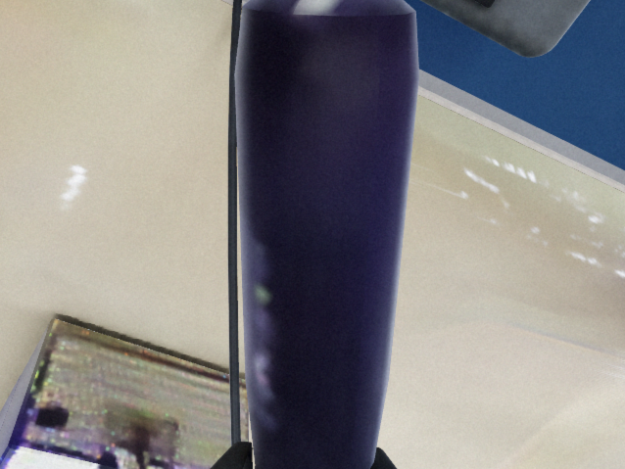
From the viewpoint of this photo, the dark purple screwdriver @ (307, 71) is 6.2 cm away.
The spot at (139, 235) lies at a distance from the dark purple screwdriver @ (307, 71) of about 23.6 cm.
The photo places the spot at (300, 144) at a depth of 6.5 cm.
Seen from the camera, the spot at (139, 235) lies at a depth of 28.2 cm.
The estimated depth of the spot at (498, 353) from the camera is 36.3 cm.
Comparing how far the spot at (43, 411) and the spot at (318, 198) are from the camera, the nearer is the spot at (318, 198).
